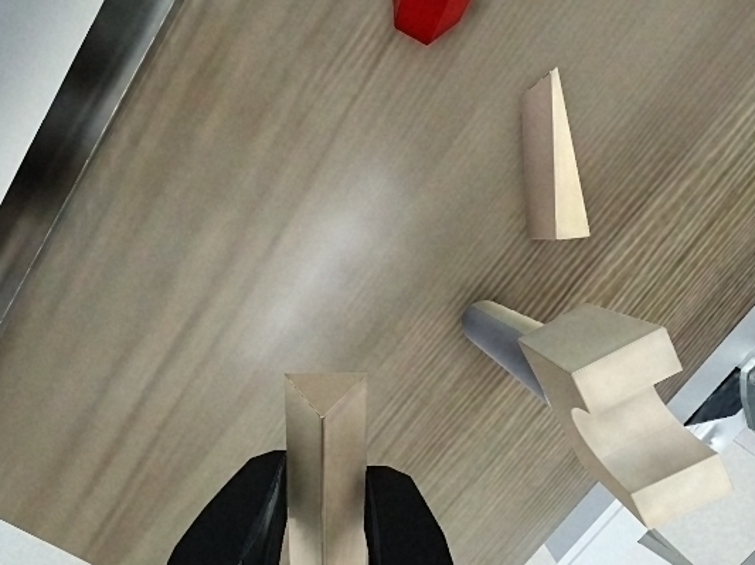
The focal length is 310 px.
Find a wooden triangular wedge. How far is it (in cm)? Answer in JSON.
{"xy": [555, 210], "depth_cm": 17.1}
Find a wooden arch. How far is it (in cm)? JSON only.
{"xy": [666, 468], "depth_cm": 9.7}
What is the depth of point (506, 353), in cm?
15.0
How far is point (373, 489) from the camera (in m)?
0.084
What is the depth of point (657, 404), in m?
0.105
